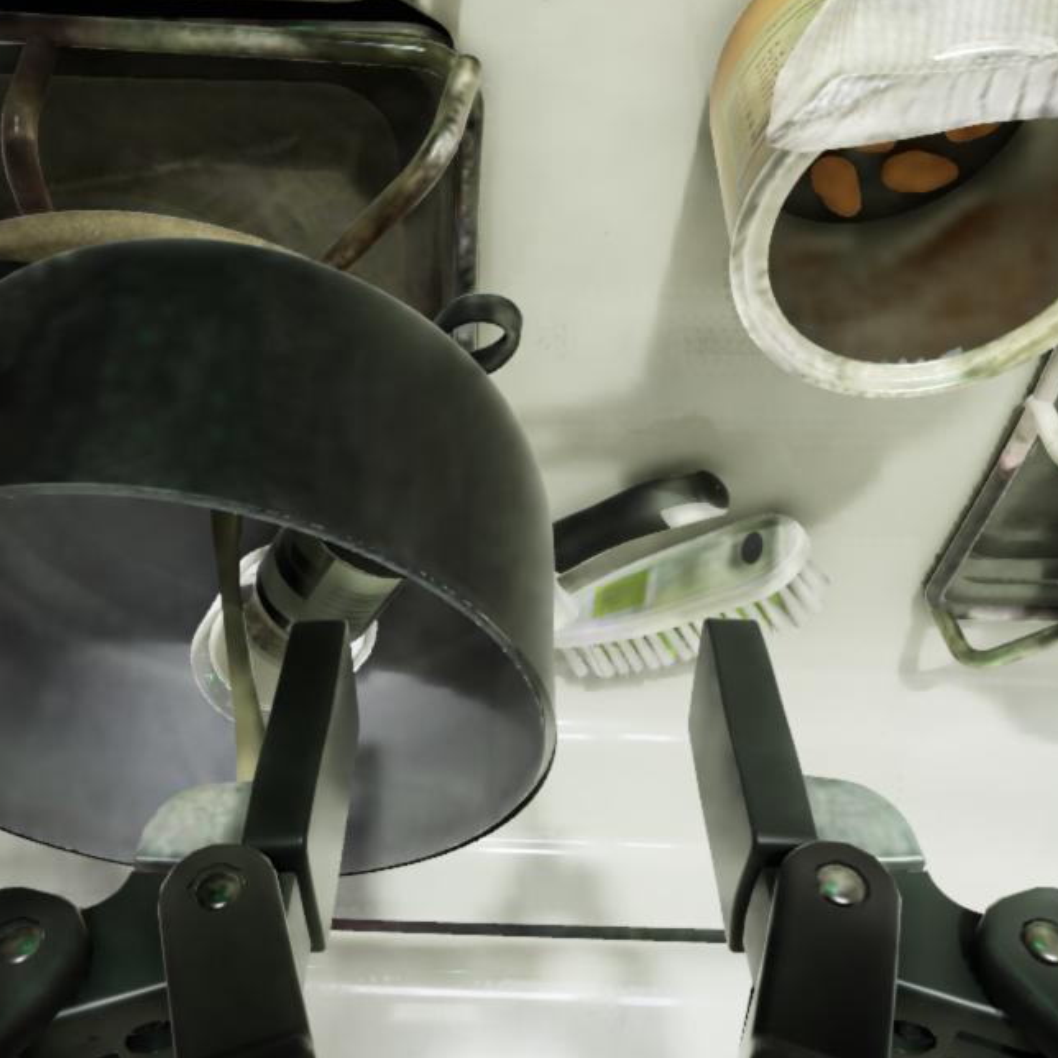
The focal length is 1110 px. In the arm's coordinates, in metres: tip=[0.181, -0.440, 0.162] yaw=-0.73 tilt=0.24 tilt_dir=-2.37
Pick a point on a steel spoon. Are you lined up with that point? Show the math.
Steel spoon: at (234, 603)
Going straight down, the gripper lands at: (524, 41)
Error right in the image ~ -0.071 m
Error up in the image ~ -0.094 m
Image right, in the arm's axes = (cos(yaw), sin(yaw)) = (cos(-0.73), sin(-0.73)) = (0.745, -0.667)
Image up, in the arm's axes = (-sin(yaw), cos(yaw)) = (0.667, 0.745)
Move = error right * image right + error up * image up = -0.071 * (0.745, -0.667) + (-0.094) * (0.667, 0.745) = (-0.116, -0.023) m
Target = tip + move = (0.181, -0.440) + (-0.116, -0.023) = (0.065, -0.463) m
Length of the move = sqrt((-0.116)**2 + (-0.023)**2) = 0.118 m
Lined up (within 0.02 m)? 0.118 >= 0.02, so no
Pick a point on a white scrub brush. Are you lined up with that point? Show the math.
White scrub brush: at (630, 608)
Going straight down, the gripper lands at: (524, 41)
Error right in the image ~ 0.040 m
Error up in the image ~ -0.193 m
Image right, in the arm's axes = (cos(yaw), sin(yaw)) = (cos(-0.73), sin(-0.73)) = (0.745, -0.667)
Image up, in the arm's axes = (-sin(yaw), cos(yaw)) = (0.667, 0.745)
Move = error right * image right + error up * image up = 0.040 * (0.745, -0.667) + (-0.193) * (0.667, 0.745) = (-0.099, -0.170) m
Target = tip + move = (0.181, -0.440) + (-0.099, -0.170) = (0.082, -0.610) m
Length of the move = sqrt((-0.099)**2 + (-0.170)**2) = 0.197 m
Lined up (within 0.02 m)? 0.197 >= 0.02, so no
